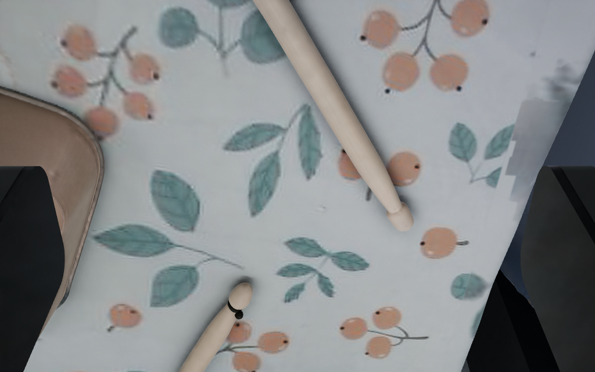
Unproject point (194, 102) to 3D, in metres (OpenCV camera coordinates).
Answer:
(-0.059, -0.048, 0.398)

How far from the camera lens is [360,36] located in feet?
1.238

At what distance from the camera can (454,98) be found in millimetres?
398

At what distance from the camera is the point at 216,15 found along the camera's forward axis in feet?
1.215

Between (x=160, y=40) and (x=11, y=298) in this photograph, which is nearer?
(x=11, y=298)

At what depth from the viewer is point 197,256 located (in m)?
0.459

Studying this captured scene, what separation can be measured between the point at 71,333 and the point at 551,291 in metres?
0.450

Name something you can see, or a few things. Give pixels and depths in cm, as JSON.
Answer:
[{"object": "wooden stick", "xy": [244, 296], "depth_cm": 46.0}]

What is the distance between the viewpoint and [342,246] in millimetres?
456

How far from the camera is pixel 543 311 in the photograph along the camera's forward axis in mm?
105

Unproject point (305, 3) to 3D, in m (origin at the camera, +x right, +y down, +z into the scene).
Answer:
(0.004, -0.096, 0.367)

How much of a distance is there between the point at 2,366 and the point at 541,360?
66.5 cm

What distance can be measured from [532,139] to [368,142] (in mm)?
99

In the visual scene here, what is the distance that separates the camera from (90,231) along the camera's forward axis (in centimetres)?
44.7

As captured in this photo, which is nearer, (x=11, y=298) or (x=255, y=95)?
(x=11, y=298)

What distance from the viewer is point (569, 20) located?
0.374 metres

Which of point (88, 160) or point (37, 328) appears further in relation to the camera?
point (88, 160)

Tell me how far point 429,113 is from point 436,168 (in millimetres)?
38
